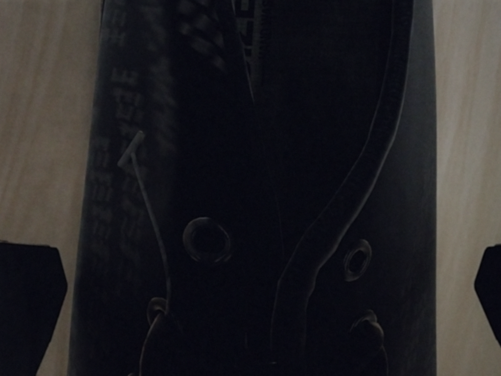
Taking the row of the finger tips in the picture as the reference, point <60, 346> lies below it.
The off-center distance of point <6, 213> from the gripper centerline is 3.2 inches to the left.
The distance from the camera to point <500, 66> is 7.0 inches.
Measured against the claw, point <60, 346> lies left.
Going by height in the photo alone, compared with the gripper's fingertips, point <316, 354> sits lower.
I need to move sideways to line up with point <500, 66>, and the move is 2.9 inches to the right.
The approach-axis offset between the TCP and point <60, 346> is 1.2 inches.
